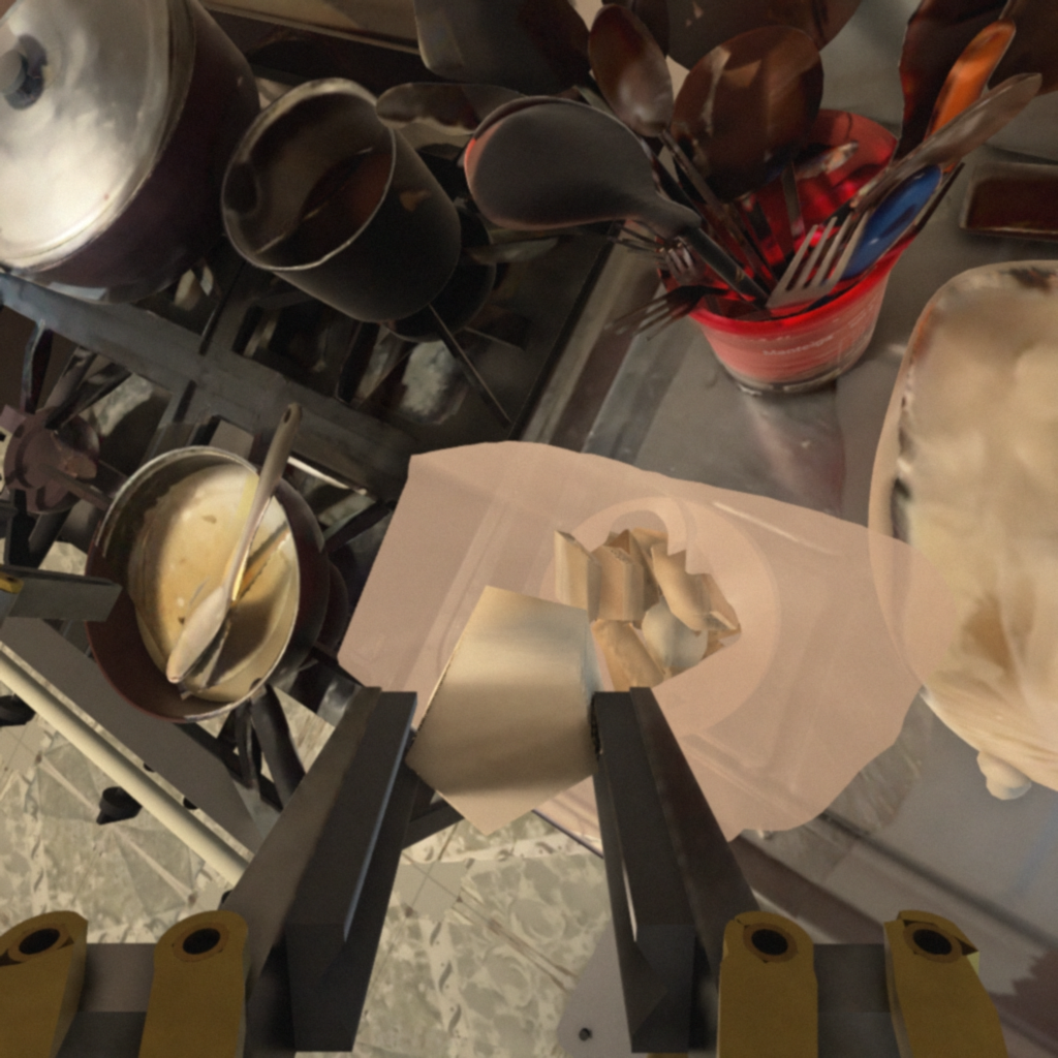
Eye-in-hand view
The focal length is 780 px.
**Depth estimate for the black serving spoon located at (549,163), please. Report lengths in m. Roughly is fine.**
0.21m

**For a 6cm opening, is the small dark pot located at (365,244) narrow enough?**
No

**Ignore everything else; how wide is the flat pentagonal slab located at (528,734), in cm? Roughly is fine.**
4cm

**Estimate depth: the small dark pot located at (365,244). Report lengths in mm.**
555mm

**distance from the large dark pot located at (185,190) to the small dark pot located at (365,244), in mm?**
269mm

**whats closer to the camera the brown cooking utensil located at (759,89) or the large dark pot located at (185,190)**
The brown cooking utensil

